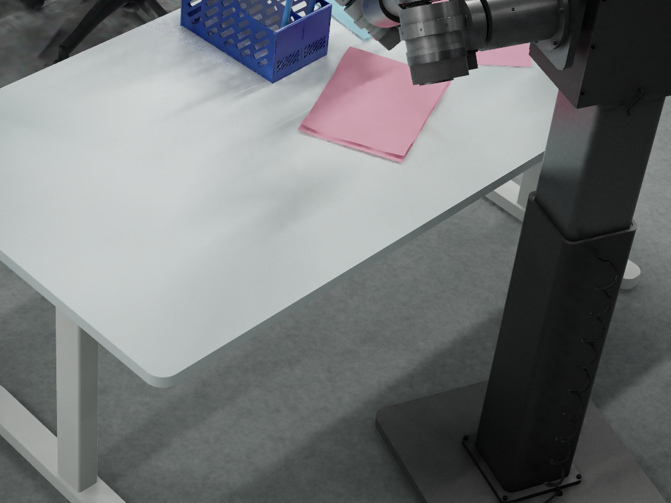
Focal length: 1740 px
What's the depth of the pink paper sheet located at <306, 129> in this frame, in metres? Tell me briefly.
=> Estimated at 3.36 m.
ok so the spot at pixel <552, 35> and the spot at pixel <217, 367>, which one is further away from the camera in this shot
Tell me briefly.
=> The spot at pixel <217, 367>, by depth.
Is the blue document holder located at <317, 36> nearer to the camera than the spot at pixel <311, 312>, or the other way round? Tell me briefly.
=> That would be the blue document holder located at <317, 36>.
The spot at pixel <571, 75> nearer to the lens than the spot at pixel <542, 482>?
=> Yes
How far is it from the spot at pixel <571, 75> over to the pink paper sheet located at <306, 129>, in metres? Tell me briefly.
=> Around 0.62 m, point to point.
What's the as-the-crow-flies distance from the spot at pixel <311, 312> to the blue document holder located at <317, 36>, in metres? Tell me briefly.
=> Estimated: 0.82 m.
